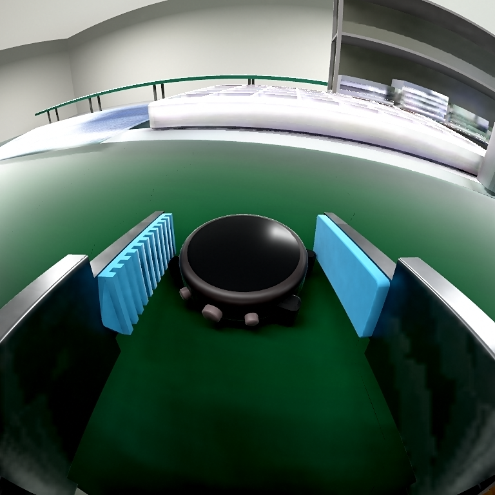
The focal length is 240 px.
<question>Compute the x-y correction (end-effector frame, no approach) needed to point the gripper at the white compartment tray at pixel (407, 132).</question>
<answer>17 cm right; 6 cm up.</answer>
<question>Robot, how far forward along the tool axis is the white compartment tray at pixel (407, 132) from your fingertips?</question>
<answer>14 cm.</answer>
